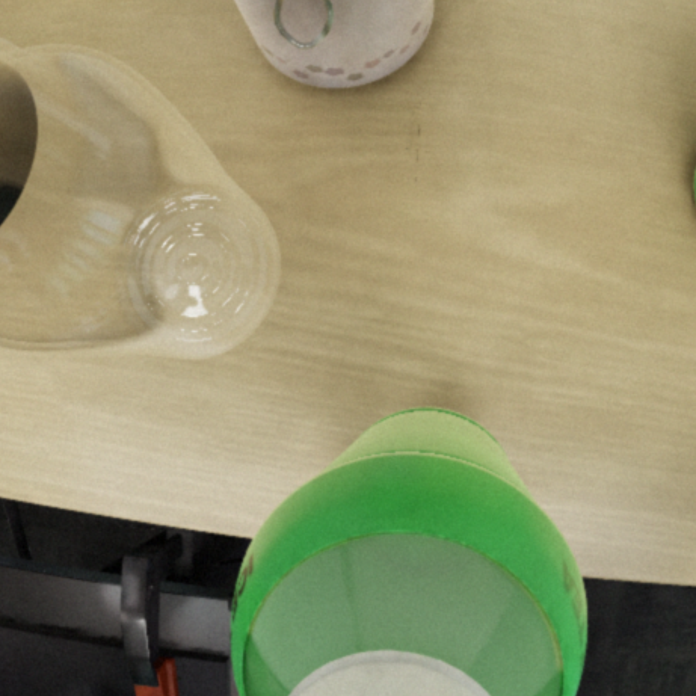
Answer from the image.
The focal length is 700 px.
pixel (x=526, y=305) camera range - 31.5 centimetres
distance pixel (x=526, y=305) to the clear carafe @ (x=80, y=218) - 21.6 centimetres
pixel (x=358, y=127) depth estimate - 32.6 centimetres
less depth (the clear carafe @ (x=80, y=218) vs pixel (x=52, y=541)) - the clear carafe @ (x=80, y=218)
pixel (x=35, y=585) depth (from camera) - 43.9 centimetres
